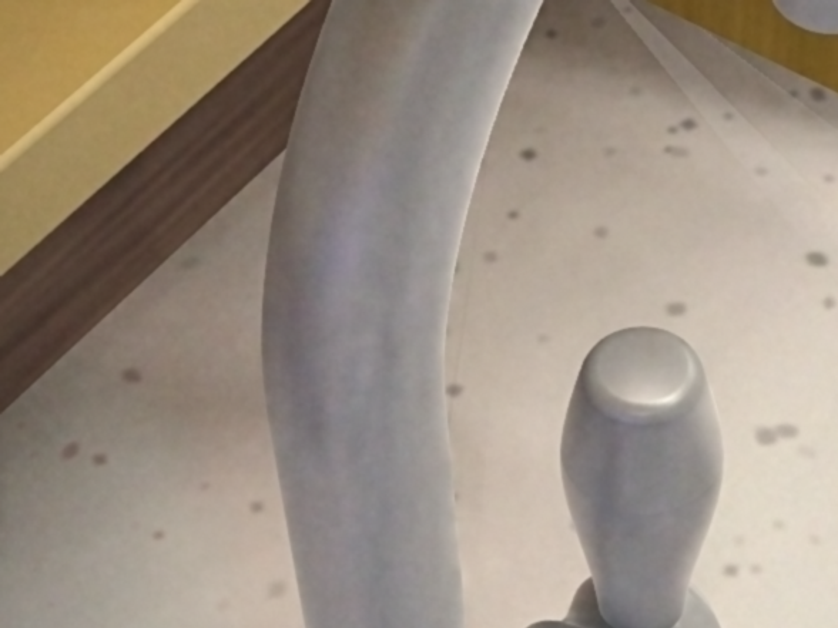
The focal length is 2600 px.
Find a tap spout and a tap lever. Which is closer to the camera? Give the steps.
Tap spout: at (327, 306), depth ≈ 25.1 cm
Tap lever: at (669, 497), depth ≈ 33.8 cm
Comparison: 25.1 < 33.8
Closer to the camera: tap spout
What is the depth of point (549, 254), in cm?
48.0
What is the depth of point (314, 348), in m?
0.254
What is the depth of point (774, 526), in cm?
44.0
